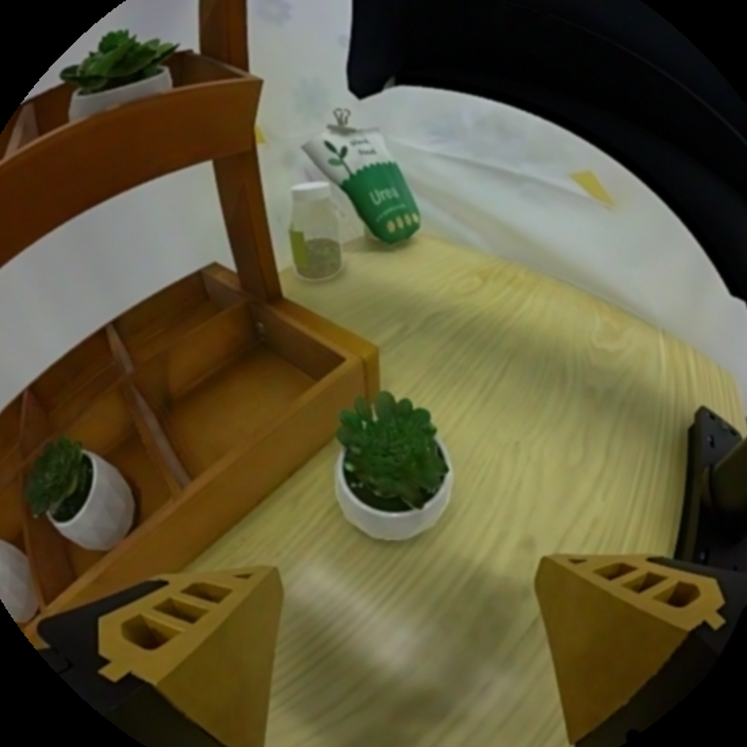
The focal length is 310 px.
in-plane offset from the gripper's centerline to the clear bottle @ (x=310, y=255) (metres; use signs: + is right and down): [-0.093, -0.162]
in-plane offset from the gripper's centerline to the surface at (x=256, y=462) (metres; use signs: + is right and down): [-0.076, -0.006]
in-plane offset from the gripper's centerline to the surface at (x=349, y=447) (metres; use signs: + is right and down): [-0.024, -0.021]
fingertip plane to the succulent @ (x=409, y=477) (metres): 0.046
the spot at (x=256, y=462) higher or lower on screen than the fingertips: higher
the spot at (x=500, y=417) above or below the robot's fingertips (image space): above
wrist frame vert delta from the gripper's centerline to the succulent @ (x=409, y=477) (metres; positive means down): -0.014
